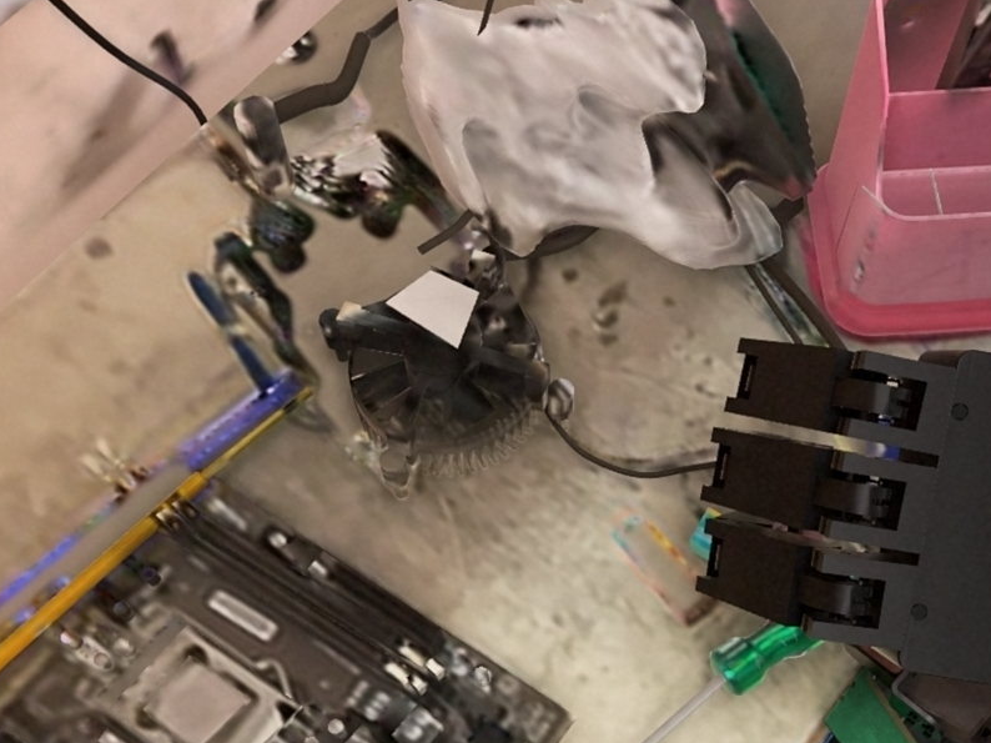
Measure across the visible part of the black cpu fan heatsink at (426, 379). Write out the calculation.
Real span ≈ 9.0 cm
Endpoints: (358, 414), (534, 324)
Span in pixels = √((534 - 358)² + (414 - 324)²) = 198 px
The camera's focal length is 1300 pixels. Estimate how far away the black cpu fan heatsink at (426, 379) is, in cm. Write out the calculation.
Depth = focal length × real span / span in pixels = 1300 × 9.0 / 198 = 59.1 cm
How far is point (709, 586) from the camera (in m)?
0.485
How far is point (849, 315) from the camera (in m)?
0.613
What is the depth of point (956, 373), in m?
0.415
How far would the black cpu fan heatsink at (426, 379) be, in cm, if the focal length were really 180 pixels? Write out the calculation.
Depth = focal length × real span / span in pixels = 180 × 9.0 / 198 = 8.2 cm
